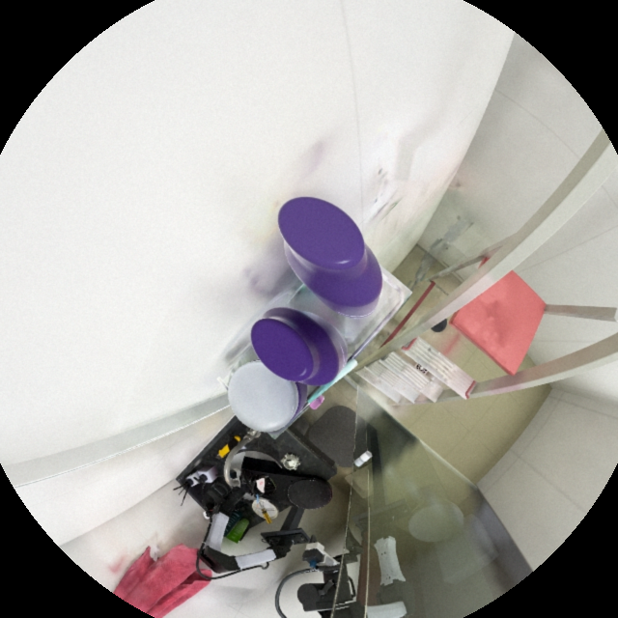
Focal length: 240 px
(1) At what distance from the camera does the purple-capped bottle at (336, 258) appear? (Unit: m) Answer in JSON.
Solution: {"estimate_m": 0.101}
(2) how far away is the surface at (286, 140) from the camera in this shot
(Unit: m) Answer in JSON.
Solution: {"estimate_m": 0.129}
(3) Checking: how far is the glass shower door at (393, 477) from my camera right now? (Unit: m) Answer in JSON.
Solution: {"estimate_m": 0.631}
